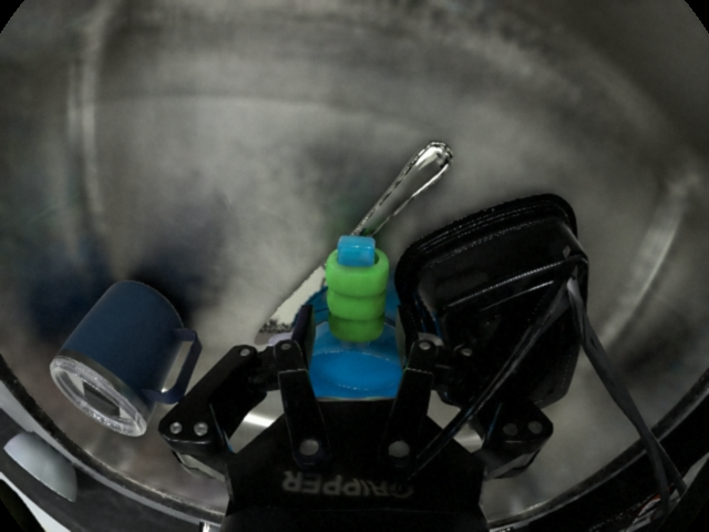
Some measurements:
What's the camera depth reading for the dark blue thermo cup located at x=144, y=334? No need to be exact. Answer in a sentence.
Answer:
Looking through the camera, the dark blue thermo cup located at x=144, y=334 is about 17 centimeters away.
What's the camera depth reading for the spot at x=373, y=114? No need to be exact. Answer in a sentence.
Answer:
Looking through the camera, the spot at x=373, y=114 is about 15 centimeters away.
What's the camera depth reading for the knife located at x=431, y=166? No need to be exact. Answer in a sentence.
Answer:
Looking through the camera, the knife located at x=431, y=166 is about 16 centimeters away.
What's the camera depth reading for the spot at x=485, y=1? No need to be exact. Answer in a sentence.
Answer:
Looking through the camera, the spot at x=485, y=1 is about 10 centimeters away.
